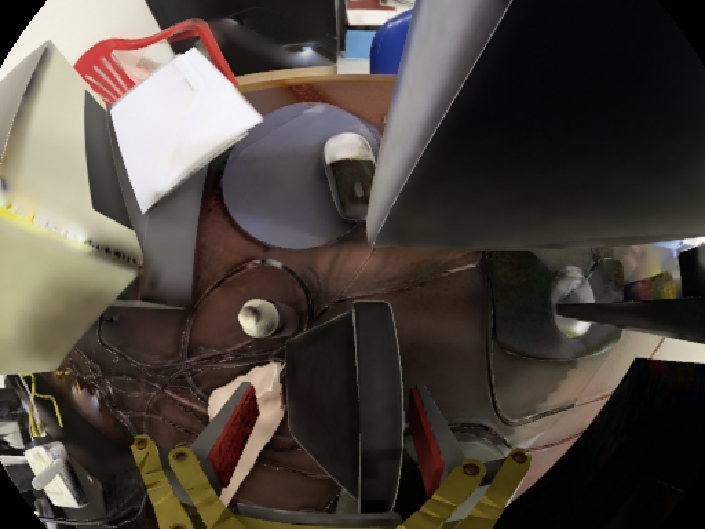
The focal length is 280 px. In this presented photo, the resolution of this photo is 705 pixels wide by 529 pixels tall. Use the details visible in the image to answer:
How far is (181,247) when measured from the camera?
11.19 inches

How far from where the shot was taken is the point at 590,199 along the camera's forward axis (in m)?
0.065

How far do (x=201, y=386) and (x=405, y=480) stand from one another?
0.860 ft

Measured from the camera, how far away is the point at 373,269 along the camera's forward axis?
314 mm

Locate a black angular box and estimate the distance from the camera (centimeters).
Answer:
[321,393], 11.3 centimeters

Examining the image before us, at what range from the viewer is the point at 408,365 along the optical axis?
0.951 ft

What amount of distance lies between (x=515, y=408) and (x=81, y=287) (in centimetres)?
47.2

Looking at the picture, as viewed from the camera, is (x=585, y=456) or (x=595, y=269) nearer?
(x=585, y=456)

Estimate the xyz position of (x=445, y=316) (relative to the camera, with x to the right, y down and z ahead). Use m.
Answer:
(0.106, 0.059, 0.302)

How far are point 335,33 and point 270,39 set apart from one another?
1.164 feet

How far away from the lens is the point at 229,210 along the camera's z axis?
330 mm

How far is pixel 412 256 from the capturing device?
12.49 inches

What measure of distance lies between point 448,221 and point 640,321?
0.230 meters

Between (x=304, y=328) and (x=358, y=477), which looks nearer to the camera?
(x=358, y=477)

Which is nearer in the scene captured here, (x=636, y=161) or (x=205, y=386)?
(x=636, y=161)

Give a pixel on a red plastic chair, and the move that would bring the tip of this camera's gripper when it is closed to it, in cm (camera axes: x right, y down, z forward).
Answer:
[189, 24], offset (-59.5, -96.5, 48.0)

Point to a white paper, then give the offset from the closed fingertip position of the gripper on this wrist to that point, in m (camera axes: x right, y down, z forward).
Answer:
(197, 126), offset (-0.149, -0.215, 0.085)

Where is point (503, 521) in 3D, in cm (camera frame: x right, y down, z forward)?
(14.8, 25.1, 15.9)

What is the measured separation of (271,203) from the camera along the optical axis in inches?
13.02

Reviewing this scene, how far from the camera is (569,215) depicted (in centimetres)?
8.6
